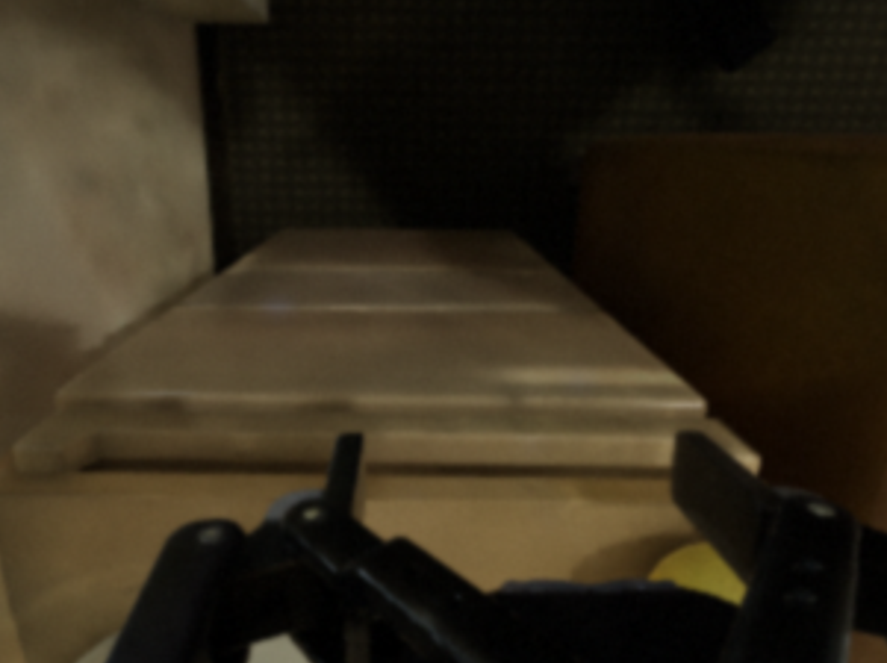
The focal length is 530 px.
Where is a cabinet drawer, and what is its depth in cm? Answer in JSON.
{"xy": [490, 381], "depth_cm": 33.0}
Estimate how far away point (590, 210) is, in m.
0.755
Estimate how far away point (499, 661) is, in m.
0.067
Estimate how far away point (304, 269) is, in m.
0.611
